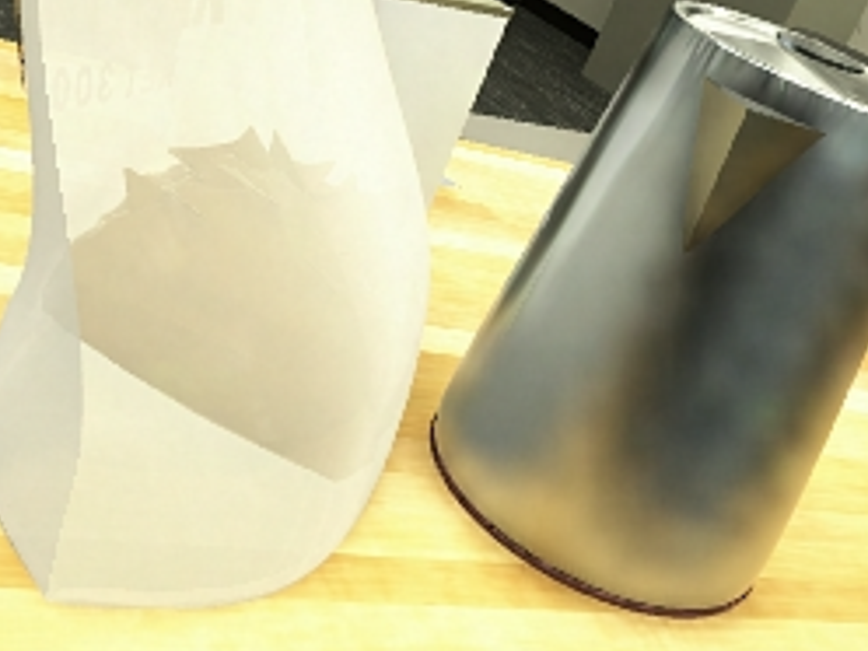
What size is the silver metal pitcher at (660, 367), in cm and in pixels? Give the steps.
Physical size ≈ 23.4 cm
Endpoints: (555, 580), (825, 38)
Size in pixels = √((825 - 555)² + (580 - 38)²) = 606 px
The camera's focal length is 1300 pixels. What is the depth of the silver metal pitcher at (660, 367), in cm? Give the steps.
Depth = focal length · physical size / size in pixels = 1300 · 23.4 / 606 = 50.2 cm
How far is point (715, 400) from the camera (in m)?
0.48
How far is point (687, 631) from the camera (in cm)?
51.9
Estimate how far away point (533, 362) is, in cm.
51.8
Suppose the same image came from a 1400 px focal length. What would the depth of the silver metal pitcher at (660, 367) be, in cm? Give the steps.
Depth = focal length · physical size / size in pixels = 1400 · 23.4 / 606 = 54.1 cm
